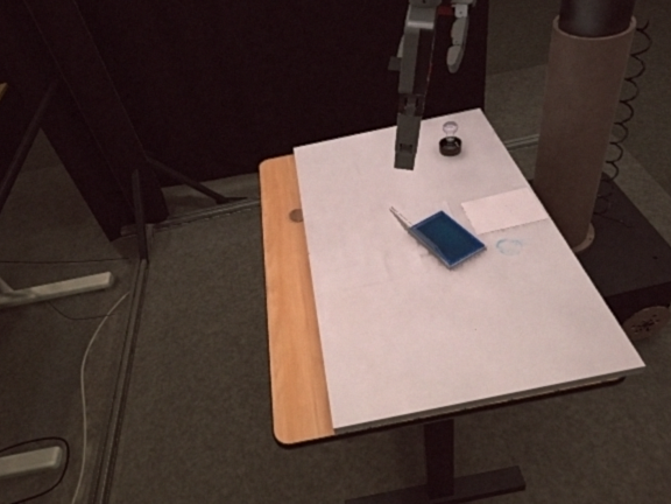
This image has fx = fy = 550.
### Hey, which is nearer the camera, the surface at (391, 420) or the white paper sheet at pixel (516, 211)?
The surface at (391, 420) is nearer.

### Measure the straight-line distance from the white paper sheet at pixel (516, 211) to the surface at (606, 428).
About 26.3in.

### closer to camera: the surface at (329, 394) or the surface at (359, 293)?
The surface at (329, 394), I think.

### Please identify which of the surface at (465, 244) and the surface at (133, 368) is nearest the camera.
Going with the surface at (465, 244).

